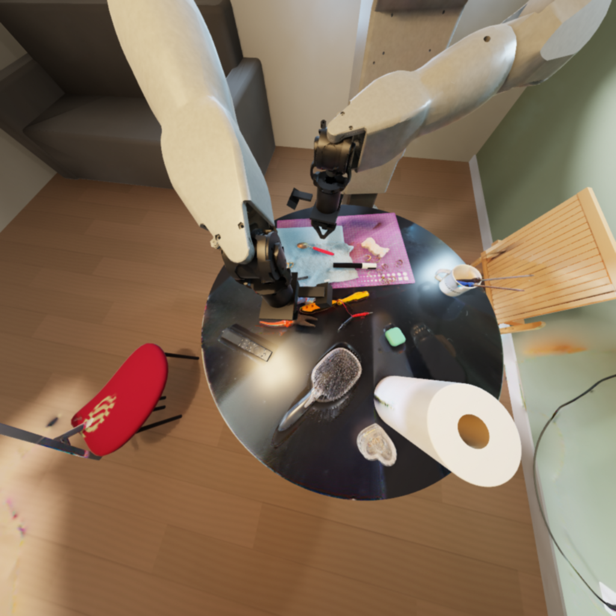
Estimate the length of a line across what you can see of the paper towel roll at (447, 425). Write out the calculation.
Physical size ≈ 12.6 cm
Endpoints: (427, 454), (477, 386)
Apparent size = sqrt((477 - 427)^2 + (454 - 386)^2) = 84 px
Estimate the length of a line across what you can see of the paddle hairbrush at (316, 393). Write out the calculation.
Physical size ≈ 27.0 cm
Endpoints: (279, 431), (354, 355)
Apparent size = sqrt((354 - 279)^2 + (431 - 355)^2) = 107 px
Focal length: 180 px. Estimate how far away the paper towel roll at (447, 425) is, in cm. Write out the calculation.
Distance from the camera = focal length * physical size / apparent size = 180 * 12.6 / 84 = 27.0 cm
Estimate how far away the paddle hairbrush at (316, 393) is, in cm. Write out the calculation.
Distance from the camera = focal length * physical size / apparent size = 180 * 27.0 / 107 = 45.4 cm
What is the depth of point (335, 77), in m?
1.494
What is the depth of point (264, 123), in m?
1.662
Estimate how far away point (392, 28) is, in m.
0.369
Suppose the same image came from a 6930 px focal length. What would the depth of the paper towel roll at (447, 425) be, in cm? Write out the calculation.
Distance from the camera = focal length * physical size / apparent size = 6930 * 12.6 / 84 = 1039.5 cm
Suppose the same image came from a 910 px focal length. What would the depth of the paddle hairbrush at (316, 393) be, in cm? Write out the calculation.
Distance from the camera = focal length * physical size / apparent size = 910 * 27.0 / 107 = 229.6 cm
